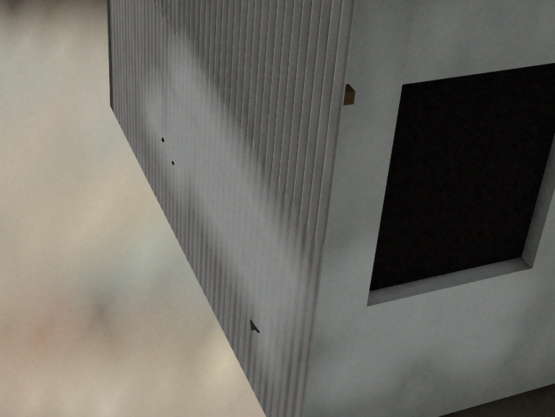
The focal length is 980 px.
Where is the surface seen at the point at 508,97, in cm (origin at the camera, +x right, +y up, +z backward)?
(90.1, 43.3, -384.1)

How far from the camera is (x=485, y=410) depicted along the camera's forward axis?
4.774m

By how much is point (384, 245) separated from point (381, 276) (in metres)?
0.172

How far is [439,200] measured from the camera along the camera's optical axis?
13.162ft

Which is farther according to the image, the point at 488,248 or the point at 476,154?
the point at 488,248

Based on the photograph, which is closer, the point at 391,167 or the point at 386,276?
the point at 391,167

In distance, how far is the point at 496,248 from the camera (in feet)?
14.196

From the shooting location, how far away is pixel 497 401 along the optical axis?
483.2 cm

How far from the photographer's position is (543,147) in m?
4.081

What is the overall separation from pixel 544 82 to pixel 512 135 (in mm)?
242

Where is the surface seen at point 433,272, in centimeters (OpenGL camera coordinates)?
(67.5, -27.6, -424.9)

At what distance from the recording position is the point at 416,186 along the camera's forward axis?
3.914m

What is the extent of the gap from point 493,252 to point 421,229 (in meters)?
0.457

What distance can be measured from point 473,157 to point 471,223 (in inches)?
13.61

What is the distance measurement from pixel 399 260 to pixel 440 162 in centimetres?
48.0

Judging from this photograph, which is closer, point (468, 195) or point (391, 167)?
point (391, 167)

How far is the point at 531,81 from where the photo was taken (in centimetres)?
384.2

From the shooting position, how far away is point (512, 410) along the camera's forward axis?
478.7 cm

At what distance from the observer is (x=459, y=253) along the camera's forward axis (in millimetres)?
4246

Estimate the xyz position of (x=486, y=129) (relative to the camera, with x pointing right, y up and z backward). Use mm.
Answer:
(828, 310, -3893)

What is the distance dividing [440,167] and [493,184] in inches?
12.47
